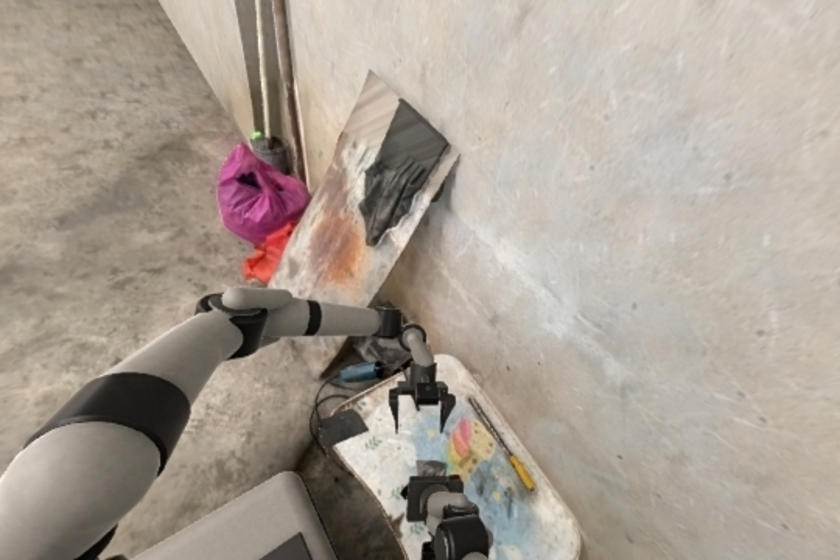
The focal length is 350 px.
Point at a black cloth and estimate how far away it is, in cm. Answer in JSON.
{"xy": [405, 168], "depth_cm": 79.9}
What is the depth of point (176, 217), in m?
1.356
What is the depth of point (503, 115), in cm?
62.5
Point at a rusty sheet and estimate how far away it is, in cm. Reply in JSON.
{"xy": [338, 265], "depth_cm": 100.1}
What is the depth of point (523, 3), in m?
0.527
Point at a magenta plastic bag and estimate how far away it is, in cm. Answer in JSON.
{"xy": [246, 207], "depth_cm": 121.2}
